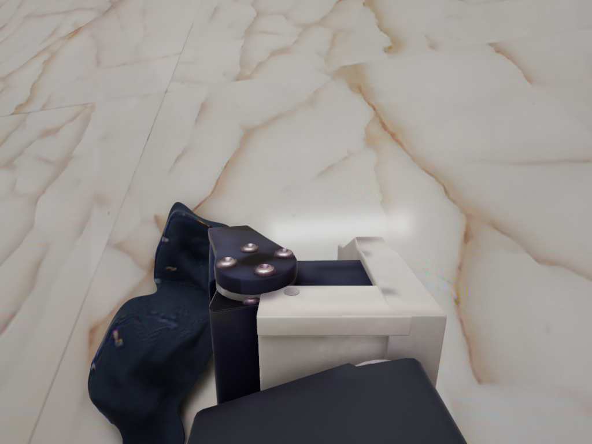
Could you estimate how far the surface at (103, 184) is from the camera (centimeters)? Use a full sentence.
In camera coordinates, the surface at (103, 184) has a depth of 38.5 cm.

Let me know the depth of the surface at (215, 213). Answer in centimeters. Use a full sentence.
The estimated depth of the surface at (215, 213) from the camera is 32.9 cm.

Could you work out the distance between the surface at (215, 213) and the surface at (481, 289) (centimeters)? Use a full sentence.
The distance of the surface at (215, 213) from the surface at (481, 289) is about 25.3 cm.

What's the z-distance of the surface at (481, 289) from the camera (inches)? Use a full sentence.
The surface at (481, 289) has a depth from the camera of 9.5 in.

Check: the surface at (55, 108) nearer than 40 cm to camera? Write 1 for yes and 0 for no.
0

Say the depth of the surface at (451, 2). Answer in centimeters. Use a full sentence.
The distance from the camera to the surface at (451, 2) is 45.6 cm.

